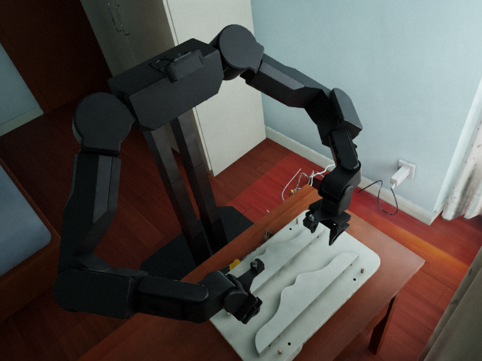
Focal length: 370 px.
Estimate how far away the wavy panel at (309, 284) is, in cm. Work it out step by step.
Real span ≈ 35.2 cm
Endpoints: (254, 339), (342, 252)
Span in the image = √((342 - 254)² + (339 - 252)²) = 124 px
Depth = focal length · real span / span in the image = 370 · 35.2 / 124 = 105.0 cm
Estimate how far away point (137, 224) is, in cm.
230.3
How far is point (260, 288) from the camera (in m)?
1.042
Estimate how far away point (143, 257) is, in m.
2.118
